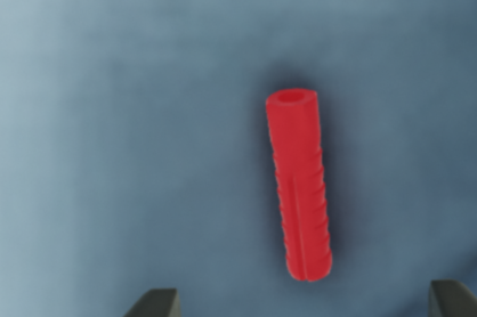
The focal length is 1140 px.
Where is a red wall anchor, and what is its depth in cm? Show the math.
Location: (288, 127)
Edge pixels: (290, 89), (309, 281)
Apparent size = sqrt((309 - 290)^2 + (281 - 89)^2) = 193 px
True size: about 2.5 cm
Depth = focal length * true size / apparent size = 1140 * 2.5 / 193 = 14.8 cm
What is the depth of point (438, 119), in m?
0.15
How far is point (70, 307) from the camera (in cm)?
15.1
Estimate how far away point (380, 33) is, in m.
0.14
